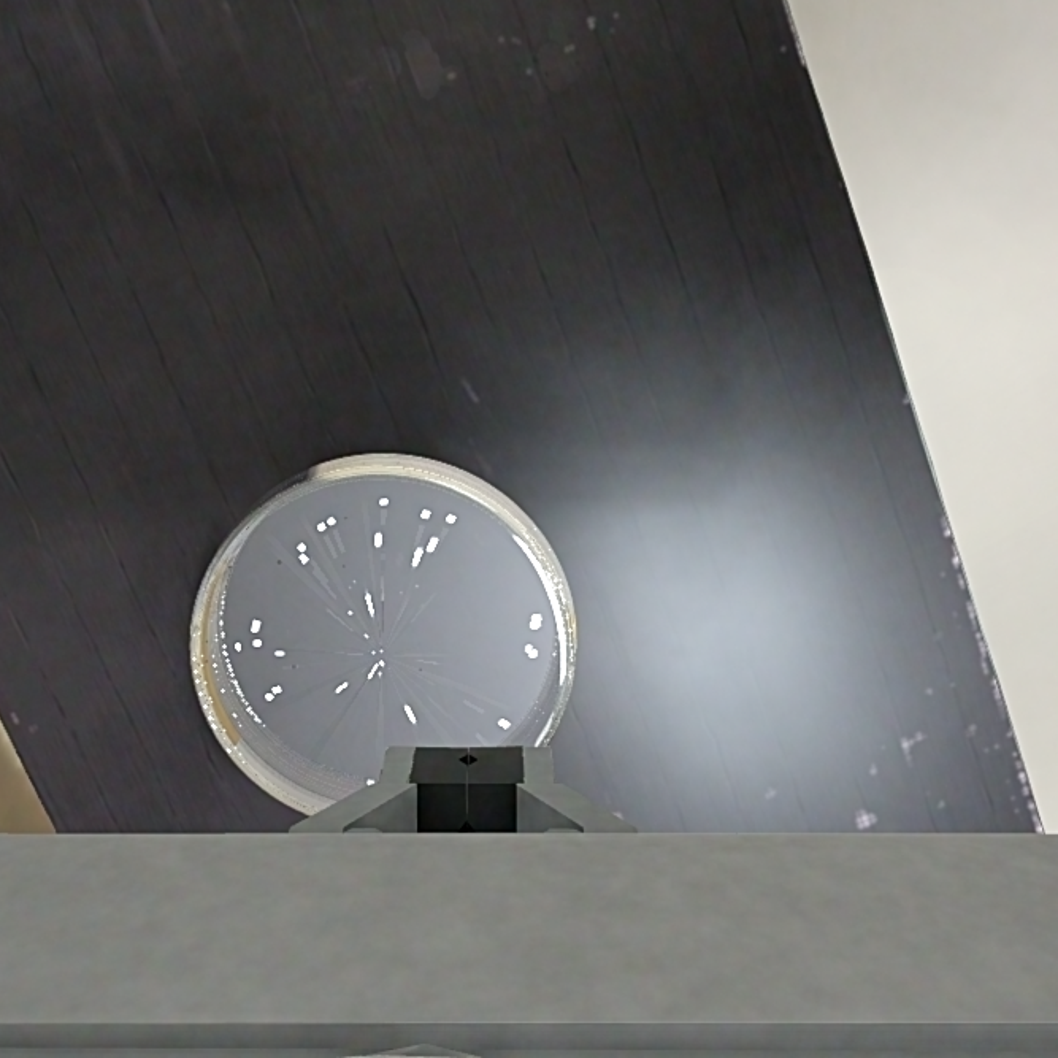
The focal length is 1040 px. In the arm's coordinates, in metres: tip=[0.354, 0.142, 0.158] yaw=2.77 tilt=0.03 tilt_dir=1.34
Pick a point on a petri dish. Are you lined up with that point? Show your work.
Petri dish: pixel (310, 625)
Going straight down, the gripper lands at: (475, 651)
Gap right in the picture ≈ -0.040 m
Gap up in the picture ≈ 0.007 m
Picture right, in the arm's axes = (cos(yaw), sin(yaw)) = (cos(2.77), sin(2.77)) = (-0.932, 0.363)
Picture up, in the arm's axes = (-sin(yaw), cos(yaw)) = (-0.363, -0.932)
Move = gap right * picture right + gap up * picture up = -0.040 * (-0.932, 0.363) + 0.007 * (-0.363, -0.932) = (0.035, -0.021) m
Goal = tip + move = (0.354, 0.142) + (0.035, -0.021) = (0.389, 0.121) m
Distance to move = sqrt(0.035^2 + (-0.021)^2) = 0.041 m
Lined up (within 0.02 m)? 0.041 >= 0.02, so no
